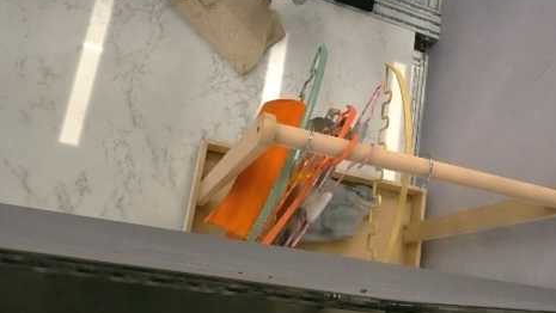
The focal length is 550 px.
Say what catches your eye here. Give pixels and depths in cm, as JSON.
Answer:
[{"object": "orange hanger", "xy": [353, 140], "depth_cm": 76.7}, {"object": "yellow hanger", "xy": [404, 90], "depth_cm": 92.7}, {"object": "crumpled beige cloth", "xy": [243, 11], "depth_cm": 138.2}, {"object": "wooden clothes rack", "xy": [530, 200], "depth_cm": 84.7}, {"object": "green hanger", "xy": [323, 51], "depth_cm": 91.9}]

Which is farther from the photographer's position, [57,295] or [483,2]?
[57,295]

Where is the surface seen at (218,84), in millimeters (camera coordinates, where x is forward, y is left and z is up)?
(1348, 131, 169)

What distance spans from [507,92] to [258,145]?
69.4 centimetres

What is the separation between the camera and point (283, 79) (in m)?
1.396

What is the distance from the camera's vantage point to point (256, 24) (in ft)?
4.534

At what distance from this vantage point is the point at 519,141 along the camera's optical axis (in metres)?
1.091

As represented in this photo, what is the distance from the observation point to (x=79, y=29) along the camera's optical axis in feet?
4.236

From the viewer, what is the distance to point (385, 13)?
4.982 ft

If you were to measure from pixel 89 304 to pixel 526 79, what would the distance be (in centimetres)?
150.6

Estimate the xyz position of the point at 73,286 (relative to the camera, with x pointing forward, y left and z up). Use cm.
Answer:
(188.5, 64.0, -41.9)

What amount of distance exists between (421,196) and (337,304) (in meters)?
0.387

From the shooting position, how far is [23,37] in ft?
4.125

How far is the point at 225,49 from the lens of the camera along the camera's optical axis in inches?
53.65

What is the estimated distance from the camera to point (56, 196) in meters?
1.208

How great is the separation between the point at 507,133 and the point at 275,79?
57.3 centimetres
